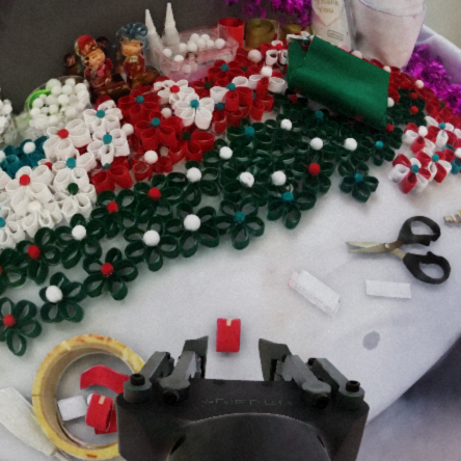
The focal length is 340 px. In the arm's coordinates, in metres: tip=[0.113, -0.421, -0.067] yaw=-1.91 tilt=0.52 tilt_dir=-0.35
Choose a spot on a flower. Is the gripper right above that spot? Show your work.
Flower: pixel (108, 285)
Spot straight below the gripper: (231, 346)
Gap right in the picture: about -0.099 m
Gap up in the picture: about 0.040 m
Picture right, in the arm's axes = (cos(yaw), sin(yaw)) = (cos(-1.91), sin(-1.91)) = (-0.333, -0.943)
Picture up, in the arm's axes = (-sin(yaw), cos(yaw)) = (0.943, -0.333)
Move = gap right * picture right + gap up * picture up = -0.099 * (-0.333, -0.943) + 0.040 * (0.943, -0.333) = (0.071, 0.080) m
Target = tip + move = (0.113, -0.421) + (0.071, 0.080) = (0.184, -0.341) m
Distance to move = sqrt(0.071^2 + 0.080^2) = 0.107 m
Lined up (within 0.02 m)? 0.107 >= 0.02, so no
